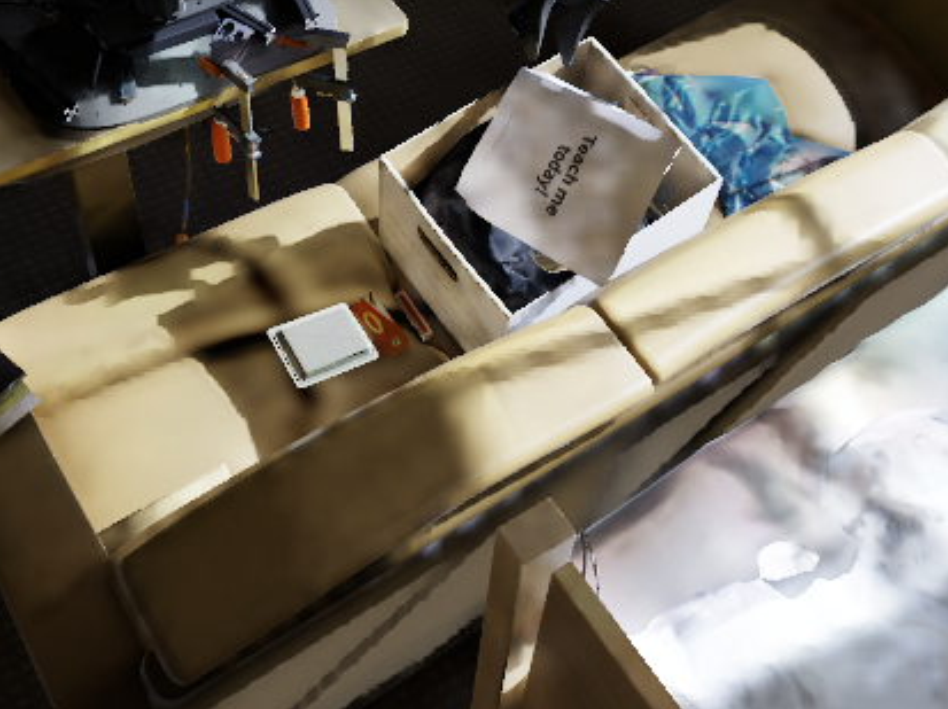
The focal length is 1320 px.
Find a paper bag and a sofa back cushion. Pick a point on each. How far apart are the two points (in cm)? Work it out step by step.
Paper bag: at (568, 157), depth ≈ 187.3 cm
Sofa back cushion: at (460, 421), depth ≈ 146.2 cm
Offset across the image ≈ 31.3 cm
Depth offset = 187.3 - 146.2 = 41.1 cm
Distance = √(offset across the image² + depth offset²) = √(31.3² + 41.1²) = 51.7 cm
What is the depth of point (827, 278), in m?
1.718
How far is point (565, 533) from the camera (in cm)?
121.3
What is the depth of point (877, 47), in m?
2.557
